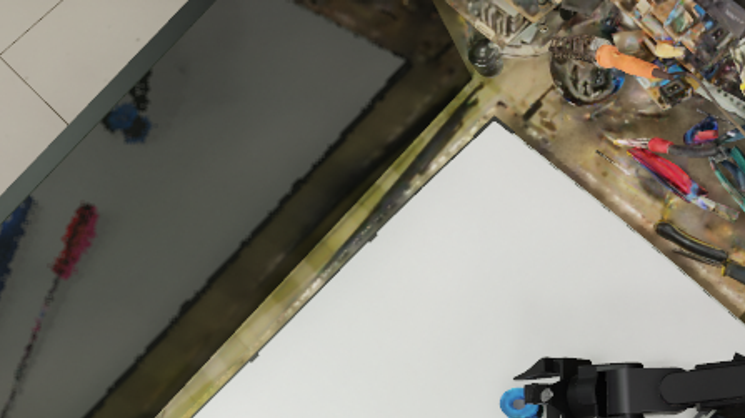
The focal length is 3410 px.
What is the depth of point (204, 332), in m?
4.608
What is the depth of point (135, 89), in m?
4.234
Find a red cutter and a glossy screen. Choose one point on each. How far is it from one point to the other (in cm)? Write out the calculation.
Red cutter: pixel (657, 167), depth ≈ 465.4 cm
Glossy screen: pixel (80, 373), depth ≈ 446.3 cm
Offset across the image ≈ 81.6 cm
Depth offset = 465.4 - 446.3 = 19.1 cm
Straight-line distance = sqrt(offset across the image^2 + depth offset^2) = sqrt(81.6^2 + 19.1^2) = 83.8 cm
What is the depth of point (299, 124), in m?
4.511
